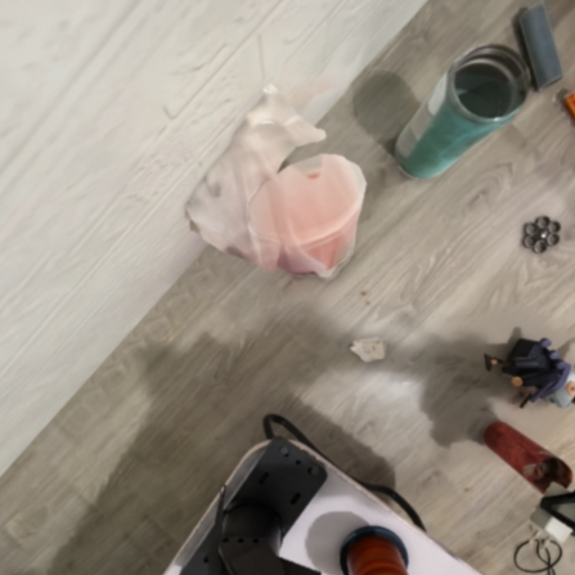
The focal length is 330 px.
Query: Tell me if the teal drink container at (474, 108) is farther away than the spot at (416, 175).
Result: Nope
Query: i need the depth for the crumpled plastic bag at (268, 220)
Give it in millimeters.
Result: 413 millimeters
Query: Compute the depth of the spot at (396, 540) in camera coordinates. Give it in millimeters.
Result: 346 millimeters
Query: How far apart, point to point, are the crumpled plastic bag at (268, 220) and the teal drink container at (474, 108) in millimeters?
Result: 353 millimeters
Query: Quick check: how far is the spot at (416, 175) from the spot at (304, 506) in millimeters?
Result: 540 millimeters
